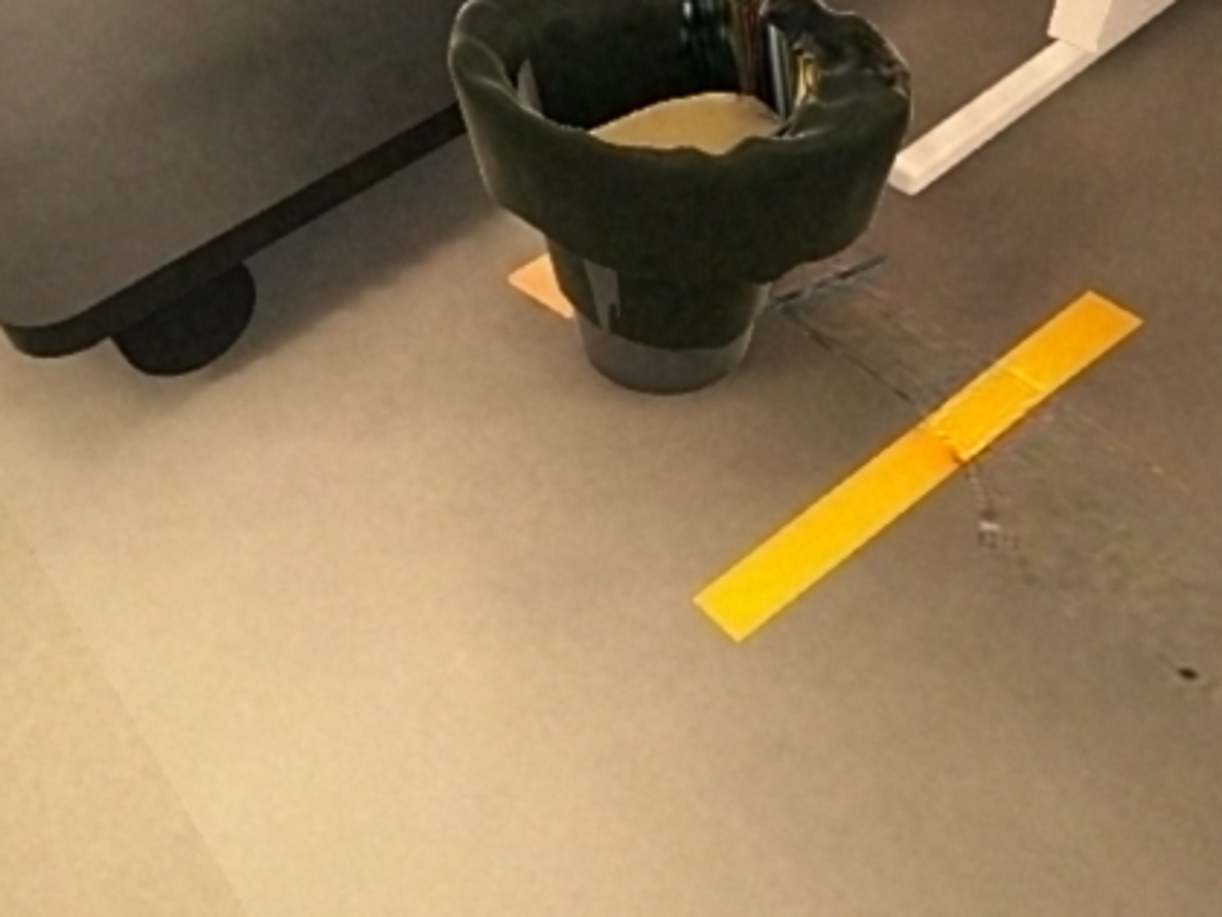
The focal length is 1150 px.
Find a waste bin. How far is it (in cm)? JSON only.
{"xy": [603, 85], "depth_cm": 82.4}
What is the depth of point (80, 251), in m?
0.870
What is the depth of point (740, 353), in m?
0.900
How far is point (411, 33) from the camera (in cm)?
103.1
